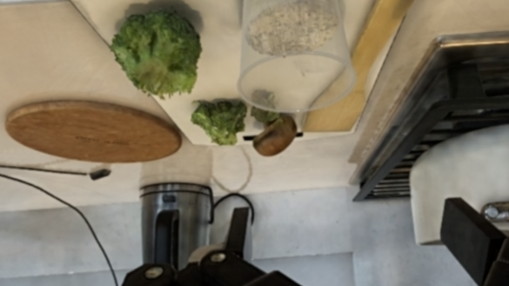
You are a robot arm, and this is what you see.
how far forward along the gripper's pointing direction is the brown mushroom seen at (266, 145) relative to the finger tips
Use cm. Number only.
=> 22.0
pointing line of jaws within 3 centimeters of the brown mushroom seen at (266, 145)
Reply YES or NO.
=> NO
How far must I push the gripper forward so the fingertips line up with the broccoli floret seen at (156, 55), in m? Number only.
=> 0.088
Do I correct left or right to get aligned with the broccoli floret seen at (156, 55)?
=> left
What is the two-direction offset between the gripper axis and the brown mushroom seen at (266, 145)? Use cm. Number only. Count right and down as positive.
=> [-4.4, 3.0]
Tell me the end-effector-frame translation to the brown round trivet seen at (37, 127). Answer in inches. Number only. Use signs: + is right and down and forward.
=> [-11.4, 0.5, 9.6]
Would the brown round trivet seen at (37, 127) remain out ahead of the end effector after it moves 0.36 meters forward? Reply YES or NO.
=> NO
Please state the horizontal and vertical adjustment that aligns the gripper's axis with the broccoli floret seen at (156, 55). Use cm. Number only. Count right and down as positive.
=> [-10.5, -6.5]
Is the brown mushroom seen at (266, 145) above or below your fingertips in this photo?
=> above
